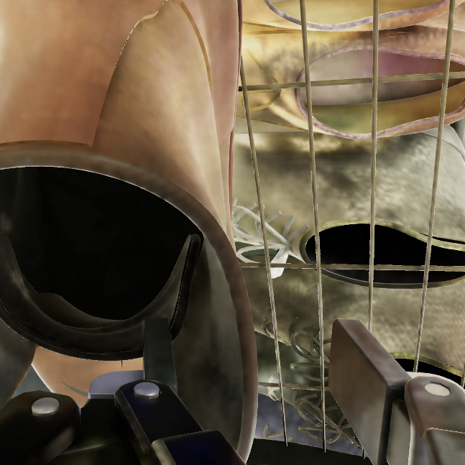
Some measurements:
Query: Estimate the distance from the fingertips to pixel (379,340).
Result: 14.6 inches.
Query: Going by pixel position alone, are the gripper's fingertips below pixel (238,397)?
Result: No.
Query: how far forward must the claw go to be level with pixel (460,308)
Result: 12.9 inches.
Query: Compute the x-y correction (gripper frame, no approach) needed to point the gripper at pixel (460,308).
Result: 9.9 inches right, then 4.8 inches down.
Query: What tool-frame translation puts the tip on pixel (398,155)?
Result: 6.5 inches right, then 0.8 inches up, then 11.2 inches forward.
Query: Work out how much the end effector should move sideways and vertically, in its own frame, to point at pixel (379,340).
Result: 6.6 inches right, then 5.4 inches down.
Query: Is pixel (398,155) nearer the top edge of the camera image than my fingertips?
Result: Yes.
